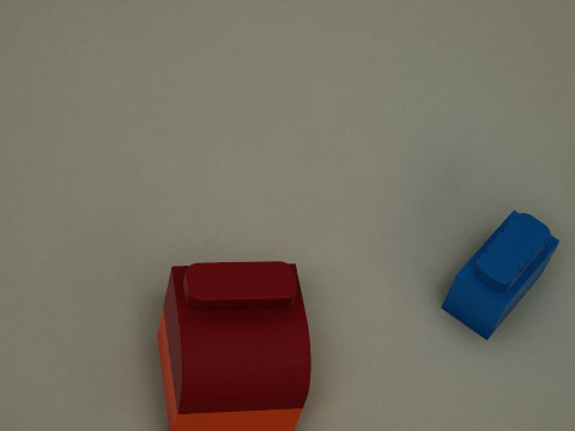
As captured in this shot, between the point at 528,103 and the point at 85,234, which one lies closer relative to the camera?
the point at 85,234

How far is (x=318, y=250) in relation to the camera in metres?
0.388

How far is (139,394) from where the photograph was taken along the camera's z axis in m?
0.349

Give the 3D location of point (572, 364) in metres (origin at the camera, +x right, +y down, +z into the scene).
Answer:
(0.077, 0.040, 0.380)

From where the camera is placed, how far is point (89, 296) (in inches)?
14.33

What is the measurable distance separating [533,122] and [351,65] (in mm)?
59

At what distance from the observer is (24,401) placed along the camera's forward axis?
341mm

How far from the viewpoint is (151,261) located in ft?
1.229

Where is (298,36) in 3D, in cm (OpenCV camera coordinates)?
(0.4, -5.6, 44.0)

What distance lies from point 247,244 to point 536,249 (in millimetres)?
78

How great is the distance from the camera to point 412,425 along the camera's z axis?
0.358 metres

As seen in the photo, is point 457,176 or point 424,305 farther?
point 457,176

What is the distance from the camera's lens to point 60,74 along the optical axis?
410 millimetres

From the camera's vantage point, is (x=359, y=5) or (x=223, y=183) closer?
(x=223, y=183)

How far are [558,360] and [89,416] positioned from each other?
0.127 metres

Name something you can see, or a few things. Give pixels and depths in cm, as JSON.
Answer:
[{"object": "red block", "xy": [218, 343], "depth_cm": 32.8}, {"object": "blue block", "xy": [512, 275], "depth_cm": 36.8}]

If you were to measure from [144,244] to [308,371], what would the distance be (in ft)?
0.225

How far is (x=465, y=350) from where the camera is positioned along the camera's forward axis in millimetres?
376
